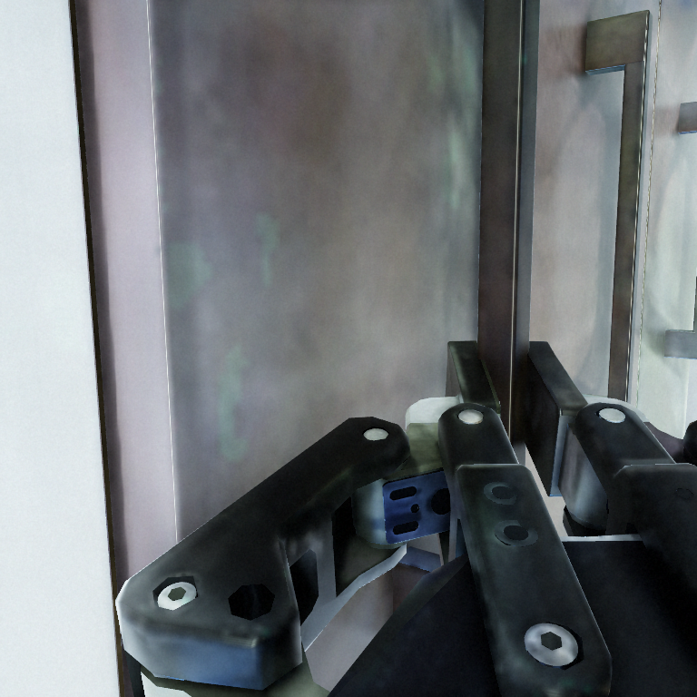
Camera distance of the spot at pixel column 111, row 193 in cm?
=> 11.2 cm
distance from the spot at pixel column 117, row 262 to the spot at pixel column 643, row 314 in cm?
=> 46.7 cm
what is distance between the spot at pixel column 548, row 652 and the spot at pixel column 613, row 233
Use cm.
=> 38.2 cm
